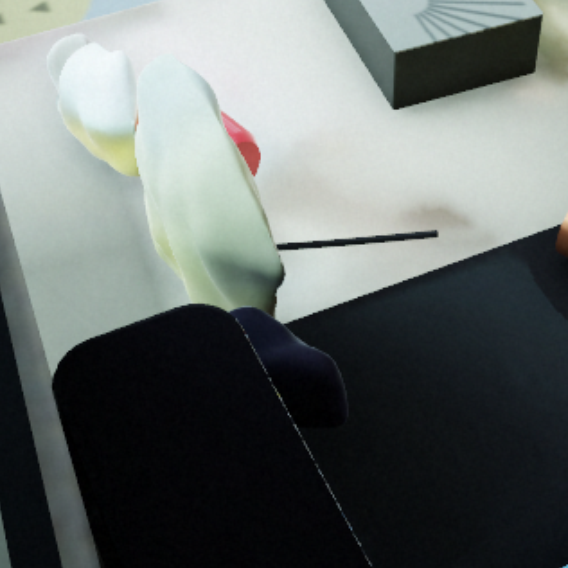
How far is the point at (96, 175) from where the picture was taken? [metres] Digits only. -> 0.422
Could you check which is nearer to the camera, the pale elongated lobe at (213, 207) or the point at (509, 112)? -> pale elongated lobe at (213, 207)
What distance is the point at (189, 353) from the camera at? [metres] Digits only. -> 0.291
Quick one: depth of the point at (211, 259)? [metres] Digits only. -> 0.330
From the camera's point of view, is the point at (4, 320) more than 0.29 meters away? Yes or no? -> No.
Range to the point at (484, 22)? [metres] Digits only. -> 0.426
